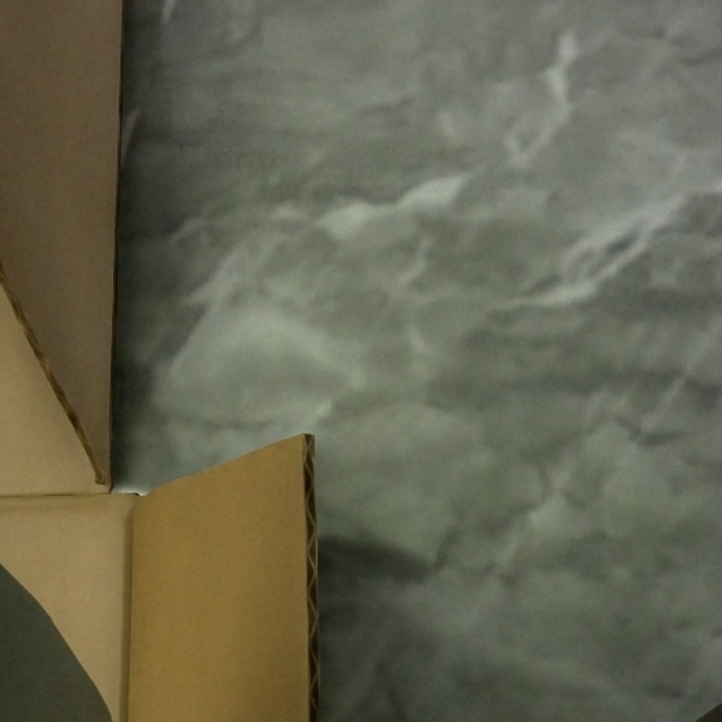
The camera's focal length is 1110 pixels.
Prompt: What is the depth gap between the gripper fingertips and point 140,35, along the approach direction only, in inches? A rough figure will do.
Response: approx. 3 in

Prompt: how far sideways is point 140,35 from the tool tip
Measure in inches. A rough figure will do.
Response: left: 1 in

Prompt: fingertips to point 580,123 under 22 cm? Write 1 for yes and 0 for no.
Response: 1

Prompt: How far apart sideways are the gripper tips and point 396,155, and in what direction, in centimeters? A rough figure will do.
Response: right: 1 cm

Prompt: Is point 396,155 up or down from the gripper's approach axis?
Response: up

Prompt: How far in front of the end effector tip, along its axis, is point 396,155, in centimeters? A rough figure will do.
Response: approx. 7 cm

